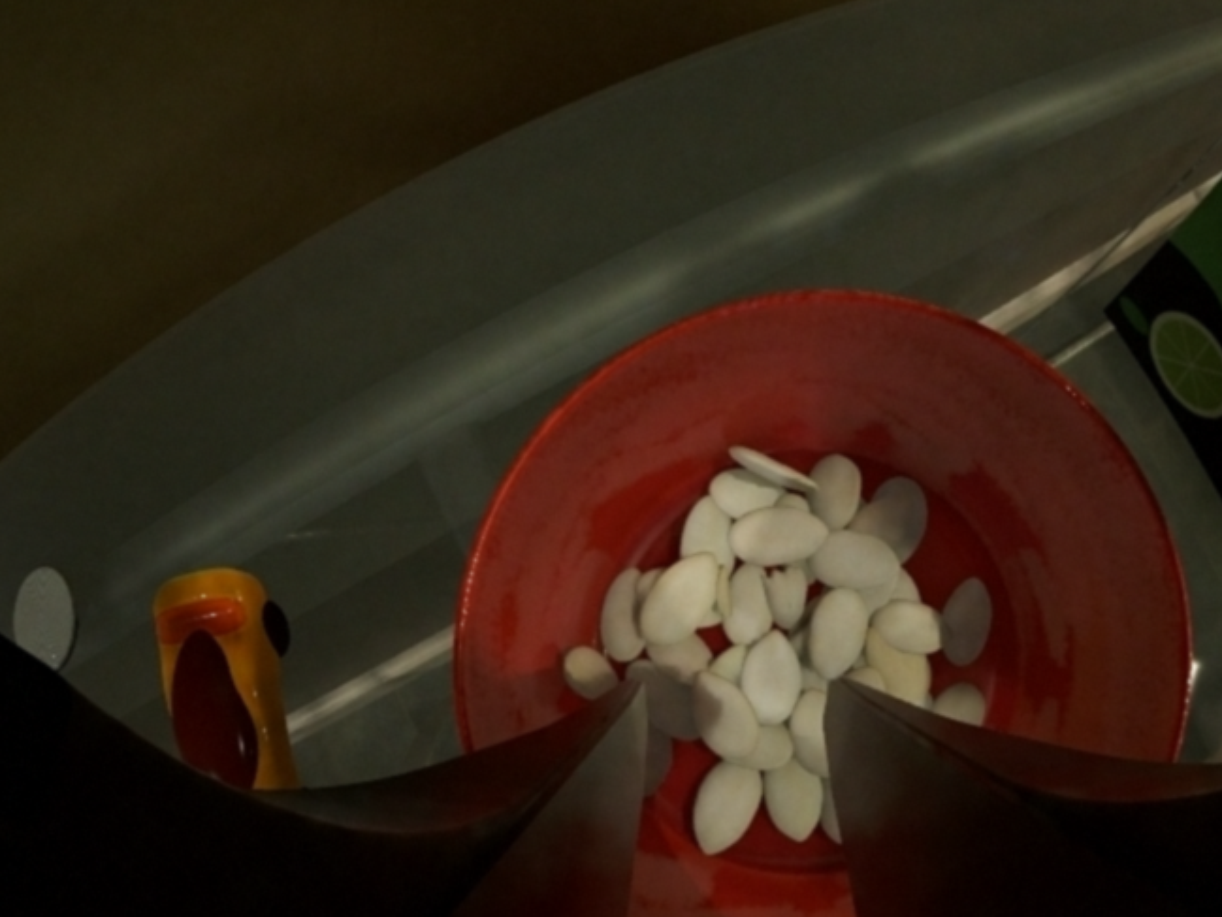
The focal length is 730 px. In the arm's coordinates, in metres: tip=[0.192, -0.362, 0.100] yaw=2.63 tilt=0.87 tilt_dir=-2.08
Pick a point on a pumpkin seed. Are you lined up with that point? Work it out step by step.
Pumpkin seed: at (836, 618)
Spot straight below the gripper: (730, 694)
Gap right in the image ≈ 0.022 m
Gap up in the image ≈ 0.014 m
Image right, in the arm's axes = (cos(yaw), sin(yaw)) = (cos(2.63), sin(2.63)) = (-0.872, 0.490)
Image up, in the arm's axes = (-sin(yaw), cos(yaw)) = (-0.490, -0.872)
Move = gap right * image right + gap up * image up = 0.022 * (-0.872, 0.490) + 0.014 * (-0.490, -0.872) = (-0.026, -0.001) m
Goal = tip + move = (0.192, -0.362) + (-0.026, -0.001) = (0.166, -0.363) m
Length of the move = sqrt((-0.026)^2 + (-0.001)^2) = 0.026 m
Lined up (within 0.02 m)? 0.026 >= 0.02, so no
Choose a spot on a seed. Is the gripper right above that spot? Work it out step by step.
Seed: at (722, 708)
Spot straight below the gripper: (730, 694)
Gap right in the image ≈ -0.002 m
Gap up in the image ≈ -0.003 m
Image right, in the arm's axes = (cos(yaw), sin(yaw)) = (cos(2.63), sin(2.63)) = (-0.872, 0.490)
Image up, in the arm's axes = (-sin(yaw), cos(yaw)) = (-0.490, -0.872)
Move = gap right * image right + gap up * image up = -0.002 * (-0.872, 0.490) + (-0.003) * (-0.490, -0.872) = (0.003, 0.002) m
Goal = tip + move = (0.192, -0.362) + (0.003, 0.002) = (0.195, -0.360) m
Length of the move = sqrt(0.003^2 + 0.002^2) = 0.004 m
Lined up (within 0.02 m)? 0.004 < 0.02, so yes
